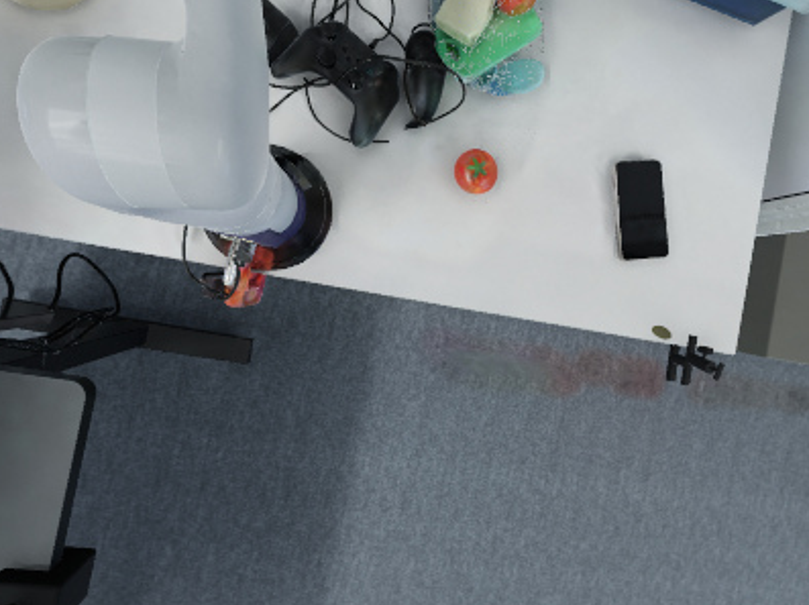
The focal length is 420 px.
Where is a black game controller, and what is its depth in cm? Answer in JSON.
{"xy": [339, 53], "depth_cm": 51.8}
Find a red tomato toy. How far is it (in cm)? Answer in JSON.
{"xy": [477, 170], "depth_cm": 55.0}
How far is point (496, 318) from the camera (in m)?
1.383
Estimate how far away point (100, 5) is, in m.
0.512
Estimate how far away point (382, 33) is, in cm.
57.6
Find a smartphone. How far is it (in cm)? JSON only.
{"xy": [649, 200], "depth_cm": 64.5}
